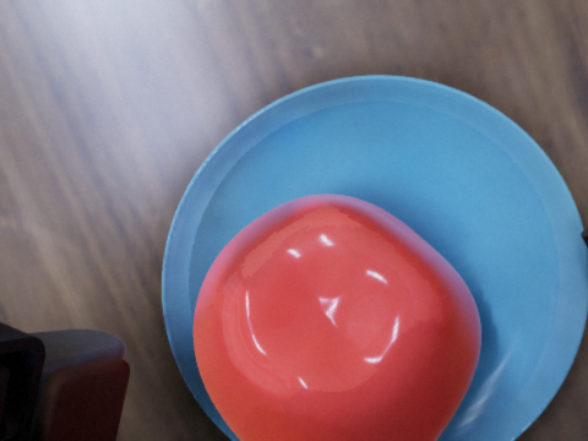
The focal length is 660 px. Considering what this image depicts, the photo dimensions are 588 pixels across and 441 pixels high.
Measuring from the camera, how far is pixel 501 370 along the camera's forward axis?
162mm

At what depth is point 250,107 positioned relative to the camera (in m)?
0.158

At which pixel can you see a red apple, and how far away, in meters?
(290, 320), 0.107 meters

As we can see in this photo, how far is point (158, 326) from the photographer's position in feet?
0.546

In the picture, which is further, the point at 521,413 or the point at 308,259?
the point at 521,413

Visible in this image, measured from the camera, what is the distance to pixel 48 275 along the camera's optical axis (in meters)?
0.165

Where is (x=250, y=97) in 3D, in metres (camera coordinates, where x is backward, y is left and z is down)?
(-0.157, 0.010, -0.029)

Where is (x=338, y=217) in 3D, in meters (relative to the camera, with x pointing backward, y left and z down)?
(-0.108, -0.007, -0.001)

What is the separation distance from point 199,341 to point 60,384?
0.026m

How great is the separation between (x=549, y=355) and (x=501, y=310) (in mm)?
15

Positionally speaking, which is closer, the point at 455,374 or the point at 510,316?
the point at 455,374

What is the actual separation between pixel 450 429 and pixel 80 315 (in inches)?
3.80

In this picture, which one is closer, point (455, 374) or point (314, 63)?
point (455, 374)

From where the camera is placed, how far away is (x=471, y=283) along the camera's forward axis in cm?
16.0

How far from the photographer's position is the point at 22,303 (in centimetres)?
16.6

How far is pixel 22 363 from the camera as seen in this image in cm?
10.5

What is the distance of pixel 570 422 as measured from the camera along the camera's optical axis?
16.9cm
